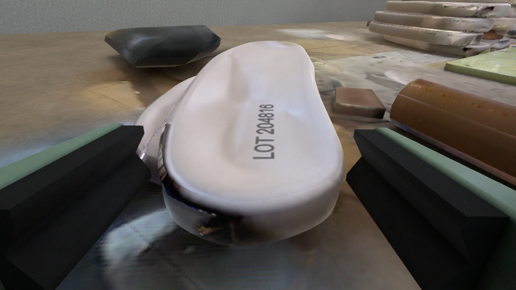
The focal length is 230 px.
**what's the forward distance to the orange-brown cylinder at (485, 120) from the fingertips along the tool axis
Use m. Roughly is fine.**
~0.04 metres

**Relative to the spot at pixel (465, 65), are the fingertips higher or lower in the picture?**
lower

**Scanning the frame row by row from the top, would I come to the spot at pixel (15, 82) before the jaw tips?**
yes

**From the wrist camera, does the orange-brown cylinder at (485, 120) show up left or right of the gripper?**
right

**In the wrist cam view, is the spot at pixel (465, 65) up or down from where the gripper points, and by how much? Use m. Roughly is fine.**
up by 0.02 metres

